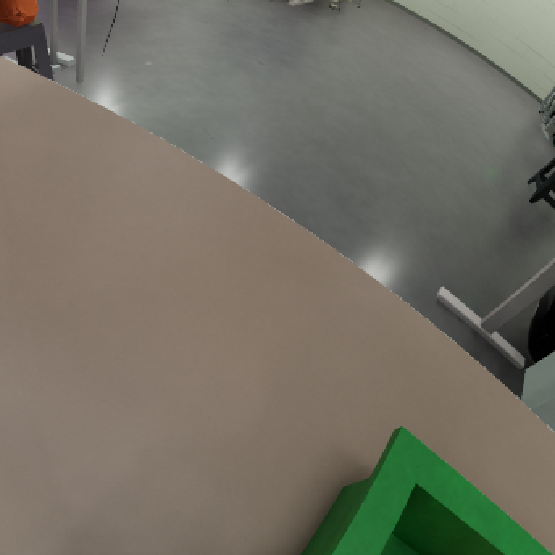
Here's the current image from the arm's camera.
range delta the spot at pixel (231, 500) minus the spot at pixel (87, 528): 4 centimetres.
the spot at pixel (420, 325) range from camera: 36 centimetres.
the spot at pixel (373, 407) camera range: 30 centimetres.
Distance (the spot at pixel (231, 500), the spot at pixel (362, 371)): 14 centimetres.
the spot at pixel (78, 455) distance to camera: 21 centimetres.
